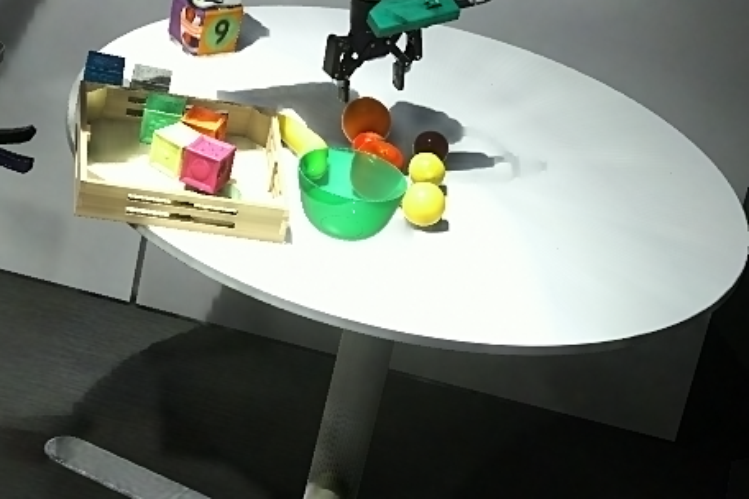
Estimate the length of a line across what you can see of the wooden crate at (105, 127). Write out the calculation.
Actual span: about 28.6 cm
Edge pixels: (74, 147), (285, 177)
Span in the image = sqrt((285 - 74)^2 + (177 - 147)^2) = 213 px
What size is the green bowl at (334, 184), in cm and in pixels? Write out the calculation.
Actual span: about 13.9 cm
Edge pixels: (300, 194), (405, 194)
Span in the image = 405 - 300 = 105 px
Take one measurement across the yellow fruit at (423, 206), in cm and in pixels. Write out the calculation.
Actual span: about 5.7 cm
Edge pixels: (423, 182), (423, 224)
Span in the image = 224 - 182 = 42 px
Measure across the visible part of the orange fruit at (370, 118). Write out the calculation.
Actual span: about 7.0 cm
Edge pixels: (341, 121), (390, 116)
Span in the image = sqrt((390 - 341)^2 + (121 - 116)^2) = 49 px
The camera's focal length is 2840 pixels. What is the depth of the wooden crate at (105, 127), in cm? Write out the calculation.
Depth = focal length * actual span / span in the image = 2840 * 28.6 / 213 = 381.3 cm
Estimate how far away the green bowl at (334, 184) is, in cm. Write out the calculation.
Depth = focal length * actual span / span in the image = 2840 * 13.9 / 105 = 376.0 cm
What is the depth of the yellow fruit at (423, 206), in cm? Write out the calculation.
Depth = focal length * actual span / span in the image = 2840 * 5.7 / 42 = 385.4 cm
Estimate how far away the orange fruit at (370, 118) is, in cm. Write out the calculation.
Depth = focal length * actual span / span in the image = 2840 * 7.0 / 49 = 405.7 cm
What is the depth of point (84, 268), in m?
4.944
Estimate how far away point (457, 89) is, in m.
4.286
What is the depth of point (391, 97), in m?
4.215
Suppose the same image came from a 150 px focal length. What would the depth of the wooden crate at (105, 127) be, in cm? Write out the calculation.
Depth = focal length * actual span / span in the image = 150 * 28.6 / 213 = 20.1 cm
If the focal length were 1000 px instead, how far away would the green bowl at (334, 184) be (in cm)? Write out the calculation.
Depth = focal length * actual span / span in the image = 1000 * 13.9 / 105 = 132.4 cm
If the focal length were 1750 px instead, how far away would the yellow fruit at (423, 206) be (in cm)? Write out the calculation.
Depth = focal length * actual span / span in the image = 1750 * 5.7 / 42 = 237.5 cm
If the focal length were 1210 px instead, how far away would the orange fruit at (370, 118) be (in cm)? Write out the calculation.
Depth = focal length * actual span / span in the image = 1210 * 7.0 / 49 = 172.9 cm
